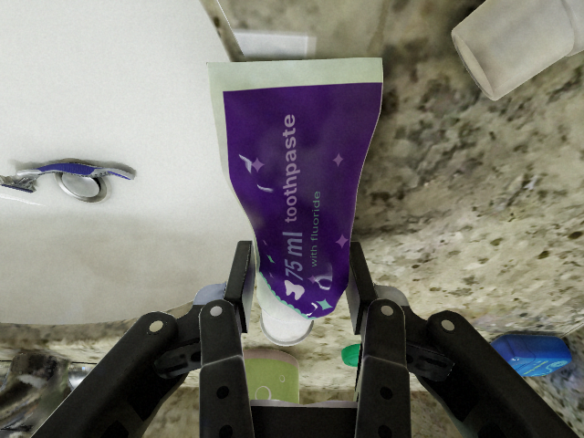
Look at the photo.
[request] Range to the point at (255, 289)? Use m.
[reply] 0.182m
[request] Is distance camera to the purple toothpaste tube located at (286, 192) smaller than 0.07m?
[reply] No
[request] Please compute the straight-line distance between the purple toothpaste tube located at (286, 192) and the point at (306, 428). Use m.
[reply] 0.066m
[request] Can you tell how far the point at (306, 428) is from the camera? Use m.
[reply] 0.072m
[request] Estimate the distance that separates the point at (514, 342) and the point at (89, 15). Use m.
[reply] 0.368m
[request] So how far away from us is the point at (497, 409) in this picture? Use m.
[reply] 0.076m
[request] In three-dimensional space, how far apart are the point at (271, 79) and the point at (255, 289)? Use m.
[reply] 0.129m
